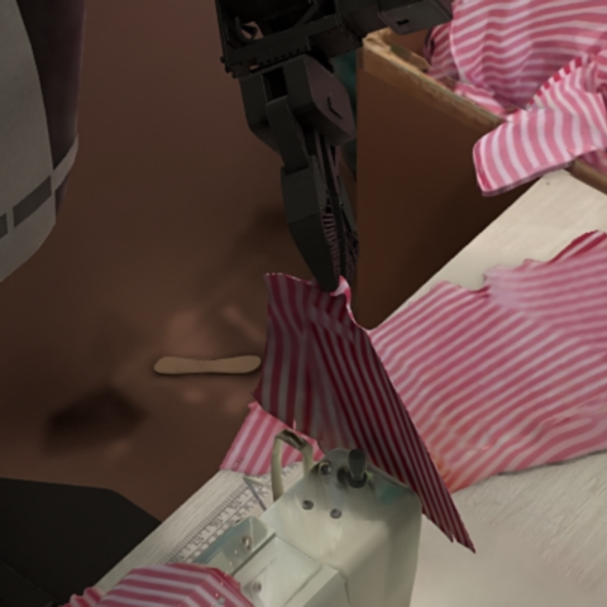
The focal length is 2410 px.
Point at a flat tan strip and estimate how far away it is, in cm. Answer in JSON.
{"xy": [163, 363], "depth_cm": 322.7}
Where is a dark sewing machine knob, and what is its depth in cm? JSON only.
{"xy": [357, 479], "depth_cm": 184.7}
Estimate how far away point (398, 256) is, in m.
2.724
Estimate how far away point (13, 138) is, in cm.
181.3
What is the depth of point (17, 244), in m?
1.903
